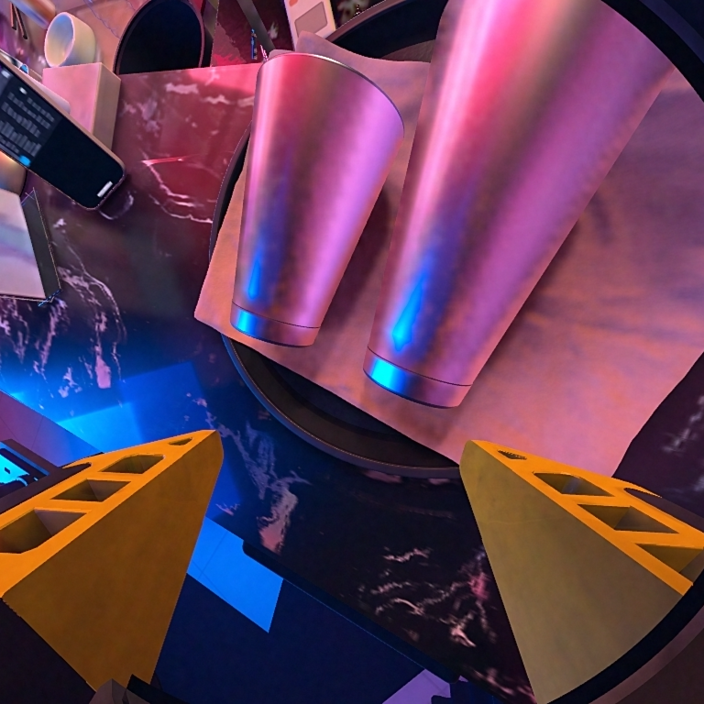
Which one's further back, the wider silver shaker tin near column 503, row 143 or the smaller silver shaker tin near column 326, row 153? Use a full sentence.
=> When the wider silver shaker tin near column 503, row 143 and the smaller silver shaker tin near column 326, row 153 are compared by camera distance, the farther is the smaller silver shaker tin.
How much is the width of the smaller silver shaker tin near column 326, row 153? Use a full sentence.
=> Side to side, the width of the smaller silver shaker tin near column 326, row 153 is about 2.9 inches.
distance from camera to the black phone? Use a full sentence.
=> Relative to the camera, the black phone sits at a depth of 9.8 inches.
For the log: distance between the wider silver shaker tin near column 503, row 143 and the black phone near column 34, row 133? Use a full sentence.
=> Taking depth into account, the wider silver shaker tin near column 503, row 143 and the black phone near column 34, row 133 are 15.0 inches apart.
